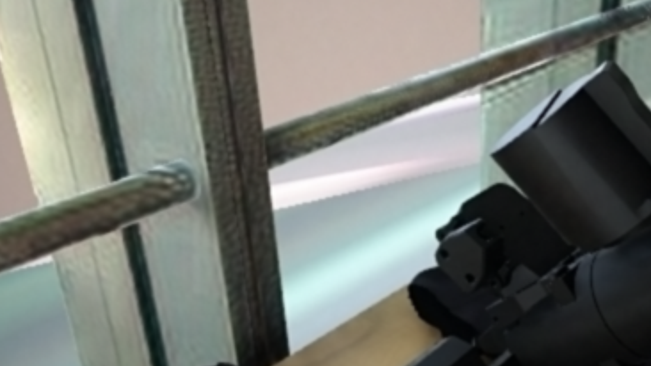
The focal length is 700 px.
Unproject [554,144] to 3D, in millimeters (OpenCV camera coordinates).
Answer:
(96, -16, 286)

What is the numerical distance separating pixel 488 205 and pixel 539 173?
82mm

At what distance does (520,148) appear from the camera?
29.4cm

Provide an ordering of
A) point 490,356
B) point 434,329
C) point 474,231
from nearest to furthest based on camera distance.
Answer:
1. point 474,231
2. point 490,356
3. point 434,329

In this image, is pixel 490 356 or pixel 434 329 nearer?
pixel 490 356

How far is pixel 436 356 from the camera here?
0.340 meters

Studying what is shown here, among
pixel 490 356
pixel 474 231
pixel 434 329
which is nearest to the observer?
pixel 474 231

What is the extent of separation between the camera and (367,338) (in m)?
0.657

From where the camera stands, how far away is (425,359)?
338mm

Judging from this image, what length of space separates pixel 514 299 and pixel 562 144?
9.8 cm

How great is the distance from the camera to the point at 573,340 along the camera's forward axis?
331 millimetres

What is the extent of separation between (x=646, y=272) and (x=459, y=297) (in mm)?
365

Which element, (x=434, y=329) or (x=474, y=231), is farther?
(x=434, y=329)

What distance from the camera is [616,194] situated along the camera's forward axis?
0.284 m

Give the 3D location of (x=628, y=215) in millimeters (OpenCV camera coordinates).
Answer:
(126, 14, 284)

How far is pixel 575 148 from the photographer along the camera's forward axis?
0.933ft

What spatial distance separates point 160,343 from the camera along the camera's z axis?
0.827 m

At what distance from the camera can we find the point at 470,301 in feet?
2.132

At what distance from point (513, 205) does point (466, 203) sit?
2.9 cm

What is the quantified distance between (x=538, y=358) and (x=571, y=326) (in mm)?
31

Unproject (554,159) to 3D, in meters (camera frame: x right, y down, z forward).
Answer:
(0.096, -0.010, 0.288)

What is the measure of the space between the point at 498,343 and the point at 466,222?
14.0 cm
